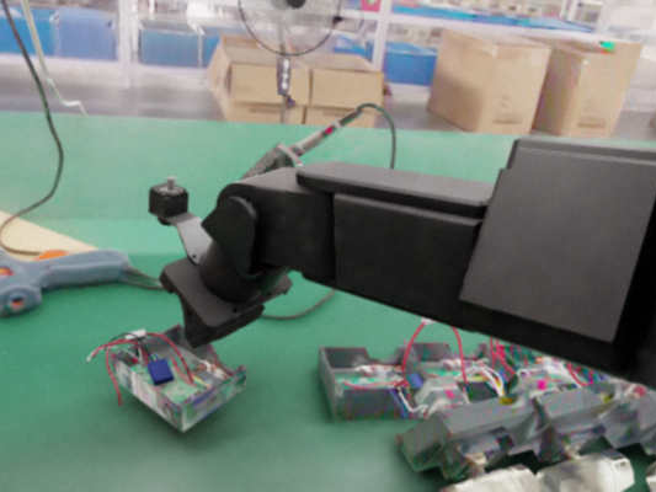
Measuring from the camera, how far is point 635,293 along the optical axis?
0.958 ft

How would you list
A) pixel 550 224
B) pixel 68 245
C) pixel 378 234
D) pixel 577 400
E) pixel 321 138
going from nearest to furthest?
pixel 550 224 < pixel 378 234 < pixel 577 400 < pixel 68 245 < pixel 321 138

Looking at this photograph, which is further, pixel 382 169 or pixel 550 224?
pixel 382 169

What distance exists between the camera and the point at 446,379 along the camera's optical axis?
545 millimetres

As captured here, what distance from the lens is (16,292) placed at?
0.65 meters

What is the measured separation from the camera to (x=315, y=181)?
415 mm

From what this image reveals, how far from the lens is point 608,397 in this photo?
0.55m

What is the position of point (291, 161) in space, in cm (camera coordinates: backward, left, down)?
(-92.5, 5.4, -12.3)

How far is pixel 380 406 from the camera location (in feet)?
1.91

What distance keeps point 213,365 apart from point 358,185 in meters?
0.27

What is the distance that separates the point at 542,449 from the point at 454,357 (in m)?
0.15

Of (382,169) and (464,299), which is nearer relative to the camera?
(464,299)

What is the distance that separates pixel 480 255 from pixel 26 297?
20.49 inches

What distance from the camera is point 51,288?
706mm

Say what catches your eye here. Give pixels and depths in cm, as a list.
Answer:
- standing fan (271, 12): 233.3 cm

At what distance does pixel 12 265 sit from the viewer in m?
0.69

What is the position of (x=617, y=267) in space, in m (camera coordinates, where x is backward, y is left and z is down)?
(-0.287, -0.128, 0.010)

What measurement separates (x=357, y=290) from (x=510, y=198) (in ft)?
0.40
